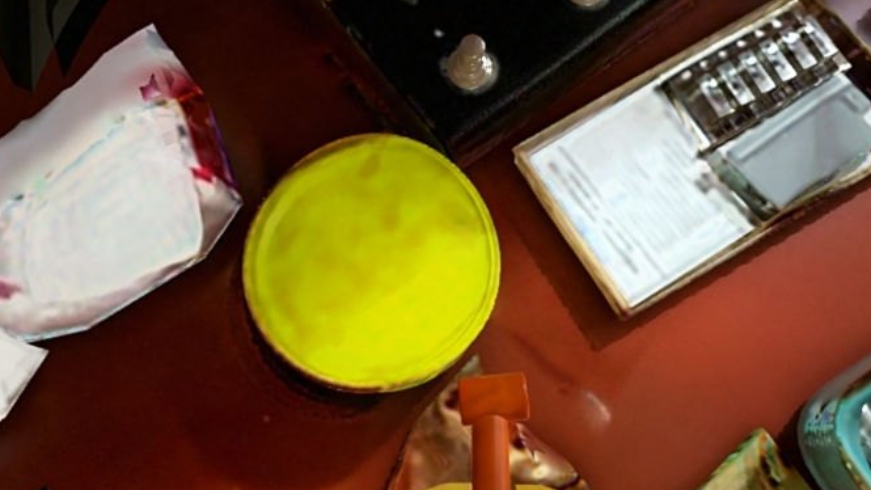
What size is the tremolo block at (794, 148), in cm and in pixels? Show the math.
True span ~ 6.9 cm
Endpoints: (733, 191), (866, 98)
Span in pixels = sqrt((866 - 733)**2 + (191 - 98)**2) = 162 px
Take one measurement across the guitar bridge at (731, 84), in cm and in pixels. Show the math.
True span ~ 7.3 cm
Endpoints: (678, 115), (826, 31)
Span in pixels = sqrt((826 - 678)**2 + (115 - 31)**2) = 170 px
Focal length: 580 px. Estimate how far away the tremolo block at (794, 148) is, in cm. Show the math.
Distance from the camera = focal length * true span / span in pixels = 580 * 6.9 / 162 = 24.7 cm
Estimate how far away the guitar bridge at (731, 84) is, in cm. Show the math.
Distance from the camera = focal length * true span / span in pixels = 580 * 7.3 / 170 = 24.9 cm
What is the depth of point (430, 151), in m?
0.214
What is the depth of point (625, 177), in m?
0.246
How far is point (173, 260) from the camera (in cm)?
24.0
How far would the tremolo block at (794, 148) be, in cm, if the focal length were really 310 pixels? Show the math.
Distance from the camera = focal length * true span / span in pixels = 310 * 6.9 / 162 = 13.2 cm
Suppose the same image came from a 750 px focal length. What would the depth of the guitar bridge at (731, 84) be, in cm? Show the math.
Distance from the camera = focal length * true span / span in pixels = 750 * 7.3 / 170 = 32.2 cm
